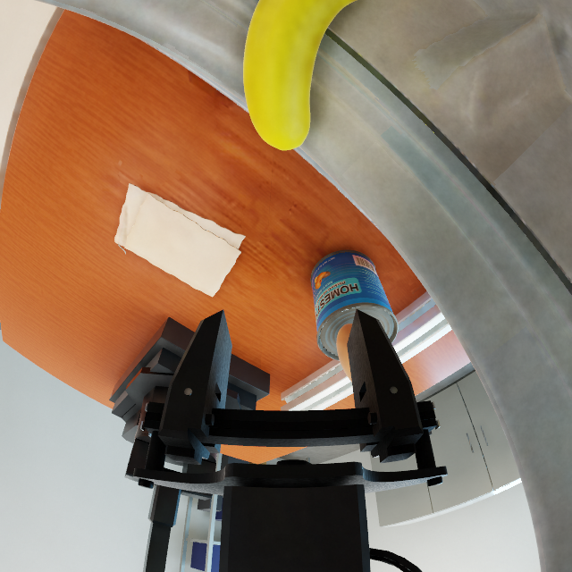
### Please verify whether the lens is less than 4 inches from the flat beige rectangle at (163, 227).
no

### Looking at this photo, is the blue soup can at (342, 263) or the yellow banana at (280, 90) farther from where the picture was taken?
the blue soup can

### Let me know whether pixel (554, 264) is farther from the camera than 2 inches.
yes

